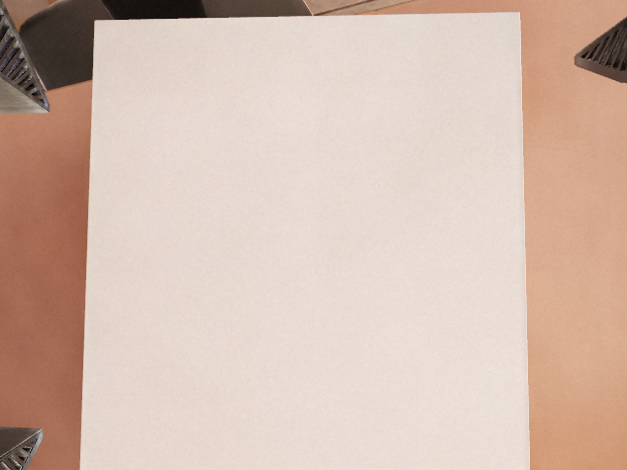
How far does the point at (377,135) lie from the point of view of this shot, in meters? Approximately 0.174 m.
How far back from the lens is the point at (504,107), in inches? It's roughly 7.0 in from the lens.
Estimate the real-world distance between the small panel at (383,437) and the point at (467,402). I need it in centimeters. approx 2.9 cm
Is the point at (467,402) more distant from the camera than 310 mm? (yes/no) no
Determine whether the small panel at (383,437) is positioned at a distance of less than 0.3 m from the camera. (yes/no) yes
